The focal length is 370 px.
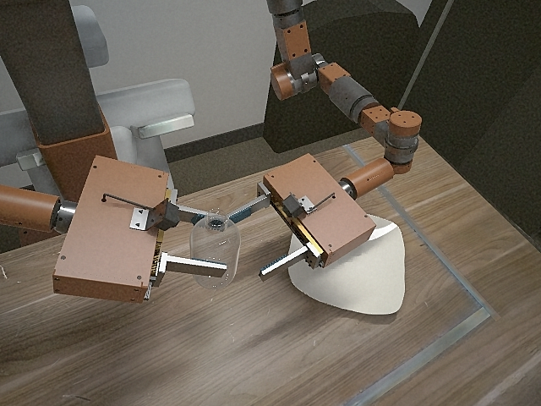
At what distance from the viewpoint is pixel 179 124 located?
2.892 ft

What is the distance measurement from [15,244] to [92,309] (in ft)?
4.092

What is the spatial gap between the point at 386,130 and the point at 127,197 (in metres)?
0.400

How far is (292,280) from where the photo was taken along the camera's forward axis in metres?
0.625

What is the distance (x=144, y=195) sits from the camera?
432 millimetres

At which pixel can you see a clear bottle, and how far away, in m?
(202, 238), 0.422 m

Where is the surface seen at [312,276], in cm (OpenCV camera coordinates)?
(7.4, 12.9, 64.9)

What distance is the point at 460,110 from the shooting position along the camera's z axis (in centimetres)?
205.8

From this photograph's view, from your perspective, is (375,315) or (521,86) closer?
(375,315)

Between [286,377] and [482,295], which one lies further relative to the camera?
[482,295]

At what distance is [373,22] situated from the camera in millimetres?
1689

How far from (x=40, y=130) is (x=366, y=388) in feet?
2.432

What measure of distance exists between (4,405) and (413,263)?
2.254 ft

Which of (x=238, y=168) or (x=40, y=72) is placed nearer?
(x=40, y=72)

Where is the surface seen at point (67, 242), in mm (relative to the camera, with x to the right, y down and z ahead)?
(-202, 39, 365)

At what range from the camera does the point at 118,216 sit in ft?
1.325

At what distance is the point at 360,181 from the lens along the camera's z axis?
558 millimetres

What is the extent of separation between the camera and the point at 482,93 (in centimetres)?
192.0
